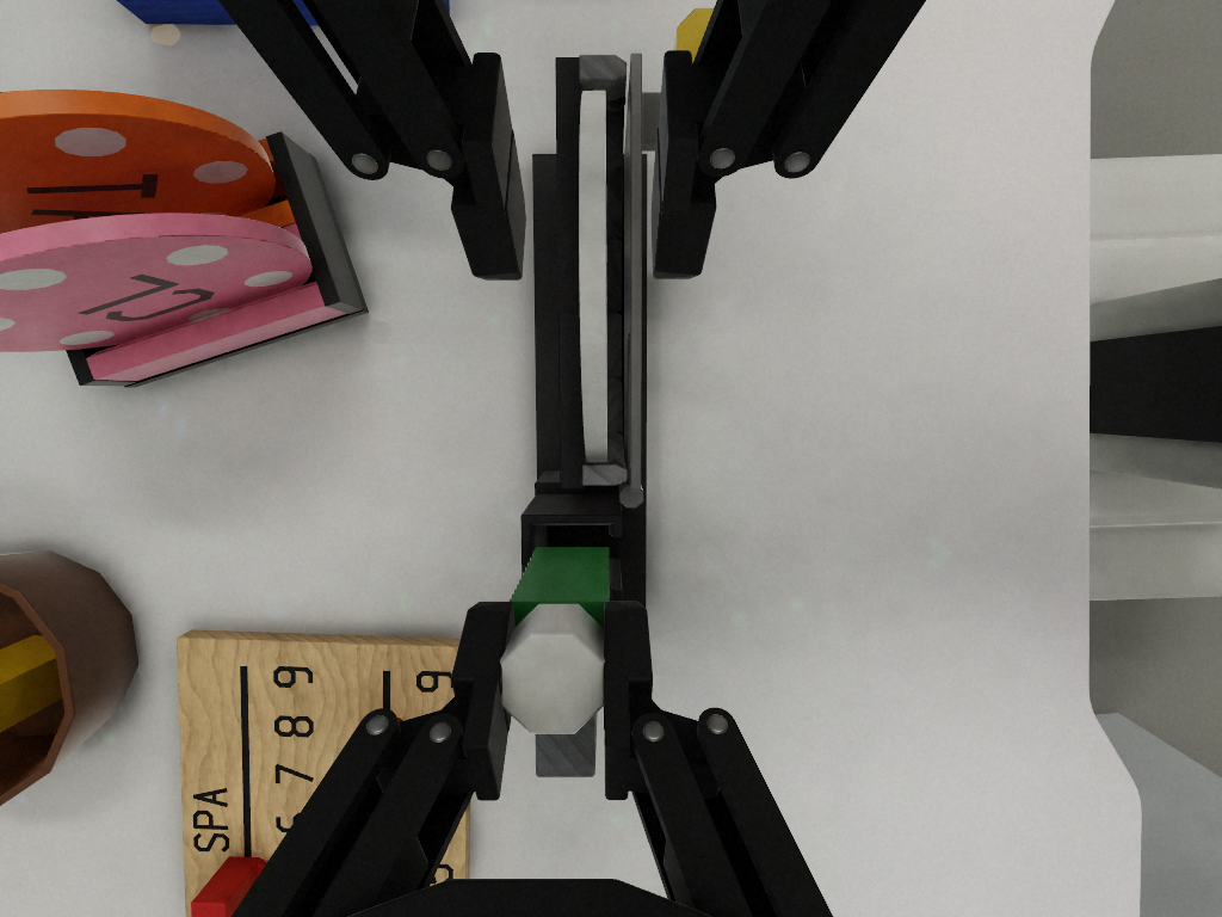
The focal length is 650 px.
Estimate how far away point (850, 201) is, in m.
0.26
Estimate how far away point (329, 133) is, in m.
0.09
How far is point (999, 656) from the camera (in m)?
0.28
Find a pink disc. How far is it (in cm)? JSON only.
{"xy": [173, 262], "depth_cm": 18.1}
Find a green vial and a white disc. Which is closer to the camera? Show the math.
Green vial: pixel (557, 644), depth ≈ 11.4 cm
White disc: pixel (596, 100), depth ≈ 15.8 cm
Comparison: 11.4 < 15.8
Answer: green vial
